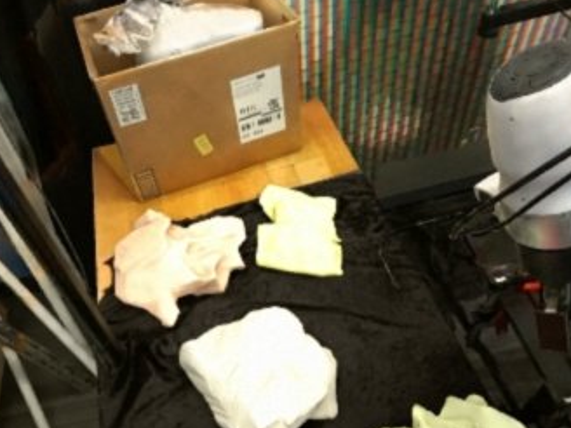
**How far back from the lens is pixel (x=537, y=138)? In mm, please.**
I'd say 436 millimeters.

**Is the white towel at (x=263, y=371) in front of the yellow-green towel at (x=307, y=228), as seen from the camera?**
yes

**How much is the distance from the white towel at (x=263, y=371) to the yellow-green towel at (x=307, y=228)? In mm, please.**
Roughly 308 millimeters.

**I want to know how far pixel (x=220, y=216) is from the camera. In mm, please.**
It's 1045 millimeters away.

